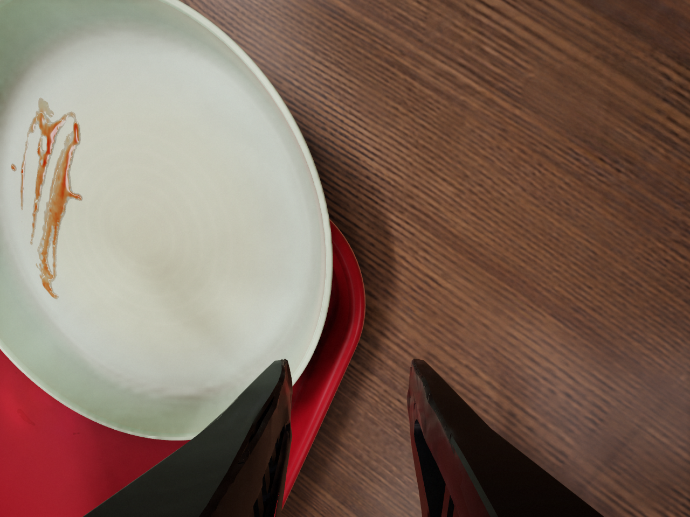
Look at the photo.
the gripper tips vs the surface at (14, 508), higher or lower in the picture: higher
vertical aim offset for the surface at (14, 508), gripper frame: 16.0 centimeters down
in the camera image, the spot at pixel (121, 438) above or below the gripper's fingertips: below
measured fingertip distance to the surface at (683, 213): 14.5 centimeters
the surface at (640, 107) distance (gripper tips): 14.7 centimeters
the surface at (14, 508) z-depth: 22.5 centimeters
